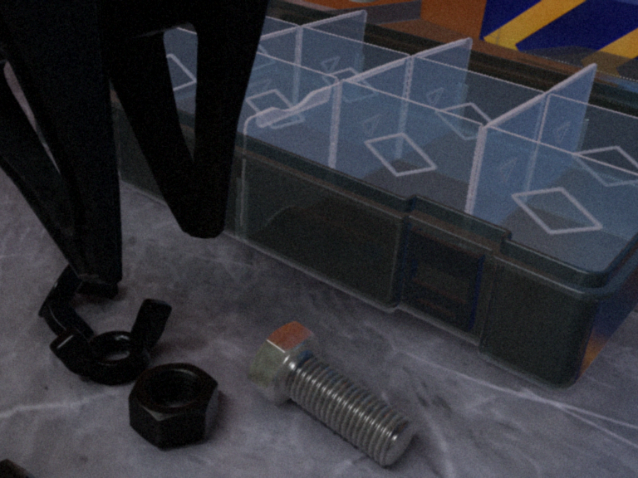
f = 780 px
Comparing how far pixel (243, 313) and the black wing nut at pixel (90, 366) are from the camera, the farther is pixel (243, 313).
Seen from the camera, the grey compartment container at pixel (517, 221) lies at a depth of 31.3 centimeters.
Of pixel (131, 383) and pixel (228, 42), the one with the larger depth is pixel (131, 383).
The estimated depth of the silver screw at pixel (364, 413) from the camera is 22.3 centimeters.
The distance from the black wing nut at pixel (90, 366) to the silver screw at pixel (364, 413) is 8.9 centimeters.
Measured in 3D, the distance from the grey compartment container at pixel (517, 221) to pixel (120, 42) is 17.1 centimeters.
